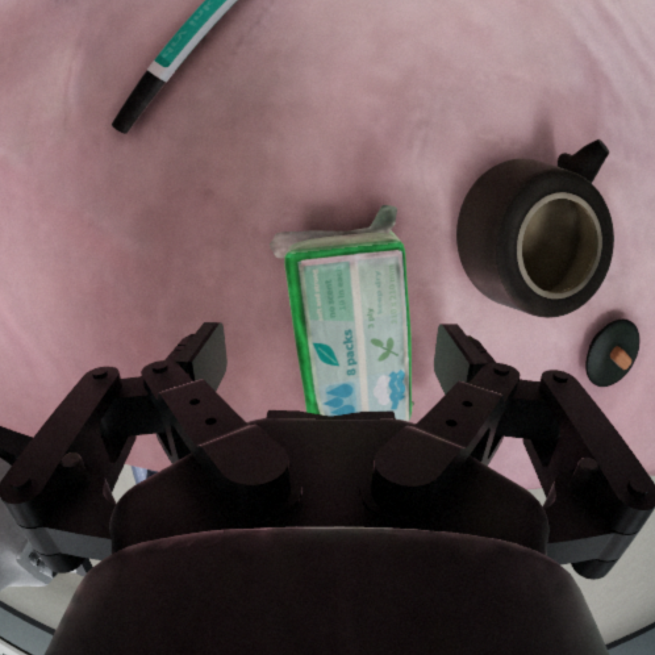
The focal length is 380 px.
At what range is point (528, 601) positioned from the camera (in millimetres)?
23

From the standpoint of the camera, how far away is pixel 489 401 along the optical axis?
0.082 m

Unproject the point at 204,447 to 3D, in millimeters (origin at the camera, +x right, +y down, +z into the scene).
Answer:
(-22, 22, 64)

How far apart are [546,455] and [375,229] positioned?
0.502ft

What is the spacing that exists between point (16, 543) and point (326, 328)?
421 millimetres

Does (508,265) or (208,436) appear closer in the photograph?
(208,436)

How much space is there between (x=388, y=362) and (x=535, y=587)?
187 mm

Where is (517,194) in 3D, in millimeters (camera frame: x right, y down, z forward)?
(99, -68, 173)

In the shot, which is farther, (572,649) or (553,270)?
(553,270)

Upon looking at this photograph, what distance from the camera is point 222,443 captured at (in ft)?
0.215

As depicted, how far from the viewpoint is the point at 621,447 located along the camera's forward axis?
2.66 inches

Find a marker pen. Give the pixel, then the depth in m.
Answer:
(171, 51), 0.178 m

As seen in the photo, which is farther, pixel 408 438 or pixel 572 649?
pixel 408 438

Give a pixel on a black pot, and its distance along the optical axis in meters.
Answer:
(510, 238), 0.181 meters

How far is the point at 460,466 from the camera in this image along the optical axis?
0.069 m

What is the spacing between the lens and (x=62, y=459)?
0.065 meters

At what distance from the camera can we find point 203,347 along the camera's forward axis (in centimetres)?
12.3

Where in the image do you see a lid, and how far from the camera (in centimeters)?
(610,347), 24.5 centimeters

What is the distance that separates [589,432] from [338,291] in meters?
0.142

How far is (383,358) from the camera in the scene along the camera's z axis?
211mm
